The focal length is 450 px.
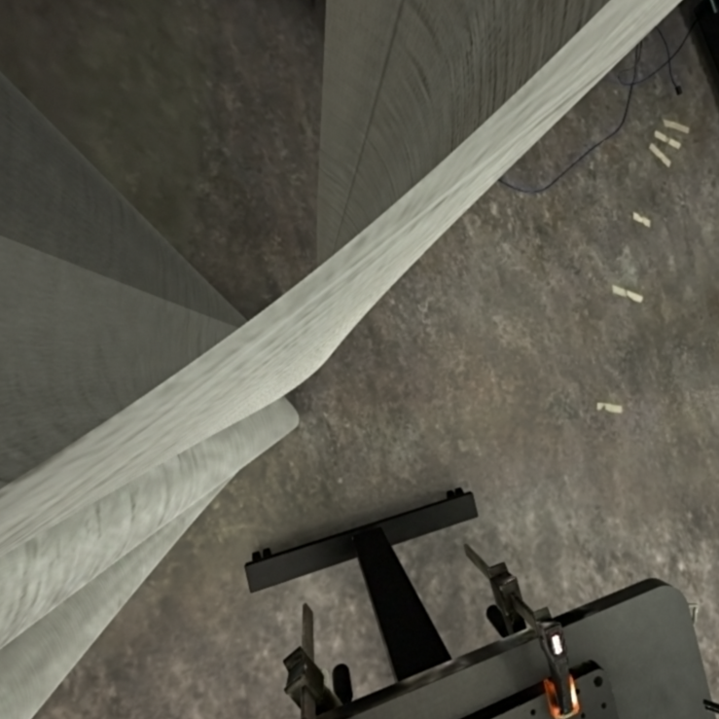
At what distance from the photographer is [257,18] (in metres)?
1.313

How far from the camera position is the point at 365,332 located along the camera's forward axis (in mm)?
1317

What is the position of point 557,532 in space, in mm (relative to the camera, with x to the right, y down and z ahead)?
(628, 544, 1367)

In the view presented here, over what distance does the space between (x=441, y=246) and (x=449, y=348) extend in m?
0.314

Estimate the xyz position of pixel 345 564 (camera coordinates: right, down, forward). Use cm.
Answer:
(-2.8, 56.9, 128.5)

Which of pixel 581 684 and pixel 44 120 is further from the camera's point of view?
pixel 581 684

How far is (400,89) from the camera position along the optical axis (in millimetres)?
156

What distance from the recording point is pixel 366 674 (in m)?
1.280

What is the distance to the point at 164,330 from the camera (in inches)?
8.32

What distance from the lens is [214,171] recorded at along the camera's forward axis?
1.282m

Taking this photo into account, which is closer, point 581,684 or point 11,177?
point 11,177

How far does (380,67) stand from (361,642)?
1.433 metres

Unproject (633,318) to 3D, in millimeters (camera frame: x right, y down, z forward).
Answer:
(940, -141, 1433)

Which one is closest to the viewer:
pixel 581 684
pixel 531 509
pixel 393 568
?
pixel 581 684

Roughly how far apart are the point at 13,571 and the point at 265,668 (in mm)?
1313

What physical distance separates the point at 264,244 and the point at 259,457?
584 mm

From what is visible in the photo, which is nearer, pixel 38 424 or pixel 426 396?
pixel 38 424

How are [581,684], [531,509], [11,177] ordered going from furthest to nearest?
[531,509] > [581,684] > [11,177]

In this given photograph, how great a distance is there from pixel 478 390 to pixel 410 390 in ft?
0.706

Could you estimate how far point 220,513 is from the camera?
1251mm

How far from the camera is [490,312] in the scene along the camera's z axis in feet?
4.488

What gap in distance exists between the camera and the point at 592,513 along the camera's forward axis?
1.385 meters

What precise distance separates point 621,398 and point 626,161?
0.824 meters
